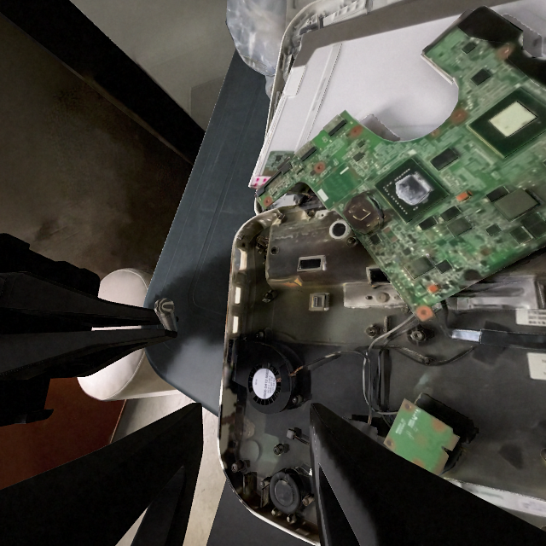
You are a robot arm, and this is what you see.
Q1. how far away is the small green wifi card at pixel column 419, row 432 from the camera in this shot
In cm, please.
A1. 14.8 cm

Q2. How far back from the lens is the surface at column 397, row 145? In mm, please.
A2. 164 mm

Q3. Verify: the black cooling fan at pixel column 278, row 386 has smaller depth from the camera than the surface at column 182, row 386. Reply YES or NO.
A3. YES

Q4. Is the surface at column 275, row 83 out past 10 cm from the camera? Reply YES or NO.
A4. YES

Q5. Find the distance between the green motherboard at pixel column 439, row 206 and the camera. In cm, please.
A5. 15.0 cm

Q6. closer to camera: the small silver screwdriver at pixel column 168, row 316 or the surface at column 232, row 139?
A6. The small silver screwdriver at pixel column 168, row 316

